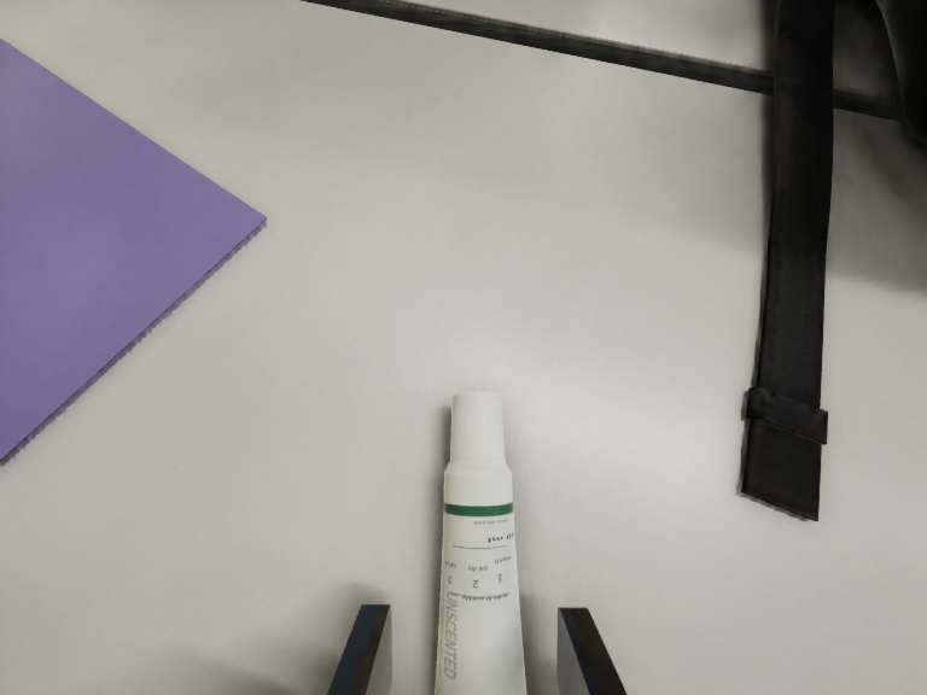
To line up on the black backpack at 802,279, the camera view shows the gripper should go up.
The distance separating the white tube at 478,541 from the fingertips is 2.2 centimetres.
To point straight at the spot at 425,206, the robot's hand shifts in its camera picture up.
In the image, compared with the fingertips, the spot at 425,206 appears higher.
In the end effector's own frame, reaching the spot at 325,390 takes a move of 5.9 centimetres left, 5.7 centimetres up and 4.9 centimetres forward.
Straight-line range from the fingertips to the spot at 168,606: 10.4 centimetres.
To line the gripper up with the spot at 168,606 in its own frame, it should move 10.1 centimetres left and 1.0 centimetres down.
